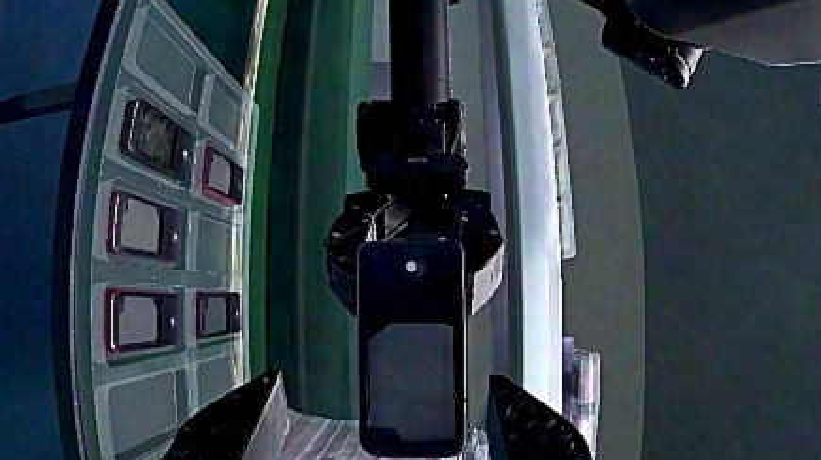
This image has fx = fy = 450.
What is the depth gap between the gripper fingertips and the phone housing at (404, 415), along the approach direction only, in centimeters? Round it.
Approx. 3 cm.
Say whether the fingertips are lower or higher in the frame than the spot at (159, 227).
Lower.
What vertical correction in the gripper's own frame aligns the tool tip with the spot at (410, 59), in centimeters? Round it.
13 cm up.
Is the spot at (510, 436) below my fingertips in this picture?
Yes.
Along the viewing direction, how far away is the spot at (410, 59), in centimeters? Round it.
Approx. 49 cm.
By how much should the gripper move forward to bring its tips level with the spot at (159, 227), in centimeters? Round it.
Approx. 23 cm.
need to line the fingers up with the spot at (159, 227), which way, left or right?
Left.
